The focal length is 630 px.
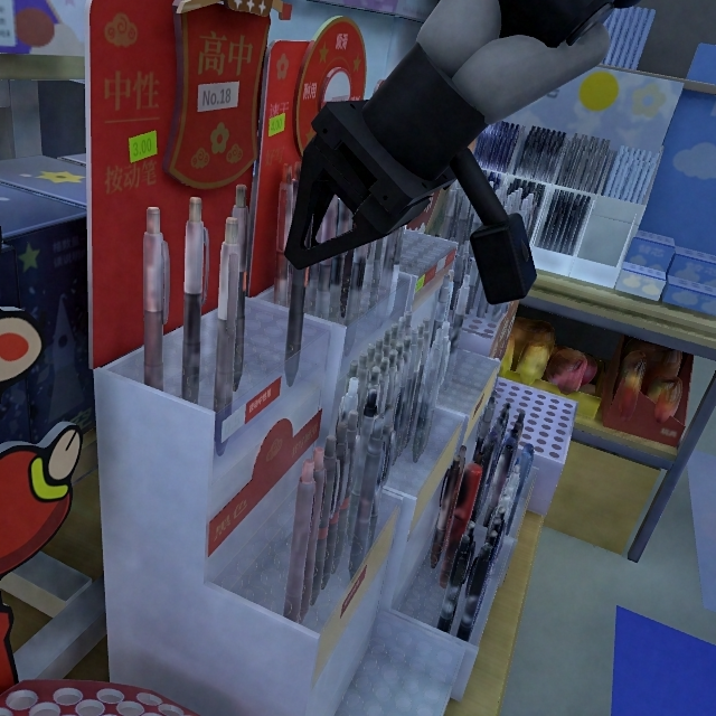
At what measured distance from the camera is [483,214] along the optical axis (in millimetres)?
347

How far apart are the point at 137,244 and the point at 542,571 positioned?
67.28 inches

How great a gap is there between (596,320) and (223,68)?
1481 millimetres

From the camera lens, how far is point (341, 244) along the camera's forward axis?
374 mm

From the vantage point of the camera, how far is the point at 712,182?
169.1 cm

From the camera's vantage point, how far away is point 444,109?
1.036 ft

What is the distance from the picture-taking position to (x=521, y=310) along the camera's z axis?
227.5 cm

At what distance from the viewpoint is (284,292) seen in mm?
495

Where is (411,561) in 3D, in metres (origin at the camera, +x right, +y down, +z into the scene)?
(0.048, 0.184, 0.574)

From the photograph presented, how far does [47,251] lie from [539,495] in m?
0.635

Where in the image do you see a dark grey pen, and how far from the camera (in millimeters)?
[295, 286], 412 millimeters

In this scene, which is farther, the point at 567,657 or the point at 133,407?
the point at 567,657

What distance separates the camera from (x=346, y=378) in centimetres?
49.5

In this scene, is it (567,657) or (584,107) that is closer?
(567,657)

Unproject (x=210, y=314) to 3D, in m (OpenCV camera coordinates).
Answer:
(-0.102, -0.030, 0.441)

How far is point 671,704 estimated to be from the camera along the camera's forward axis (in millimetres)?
1475

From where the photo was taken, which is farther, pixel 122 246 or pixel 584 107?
pixel 584 107

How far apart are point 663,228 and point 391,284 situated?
150.3cm
